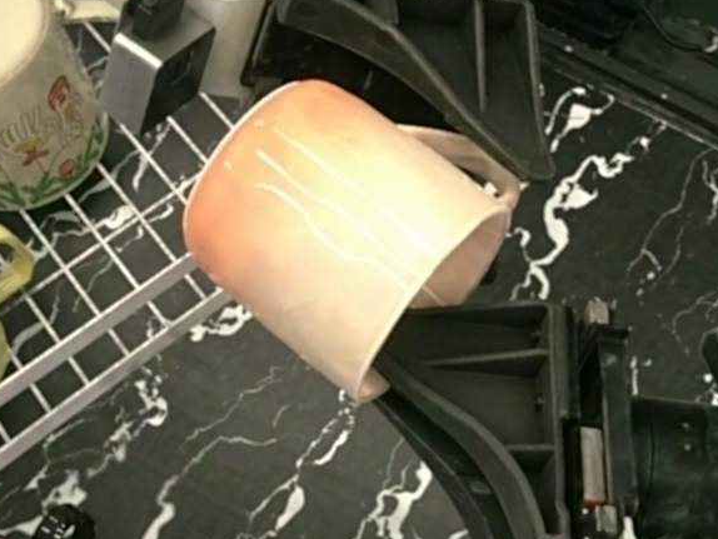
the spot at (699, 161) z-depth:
37.4 in
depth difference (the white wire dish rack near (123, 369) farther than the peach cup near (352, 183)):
12.9 in
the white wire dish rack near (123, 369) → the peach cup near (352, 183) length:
14.3 in
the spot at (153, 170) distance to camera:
38.5 in
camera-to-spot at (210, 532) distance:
33.7 in
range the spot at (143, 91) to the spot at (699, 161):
18.1 in
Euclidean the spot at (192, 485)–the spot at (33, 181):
7.9 in
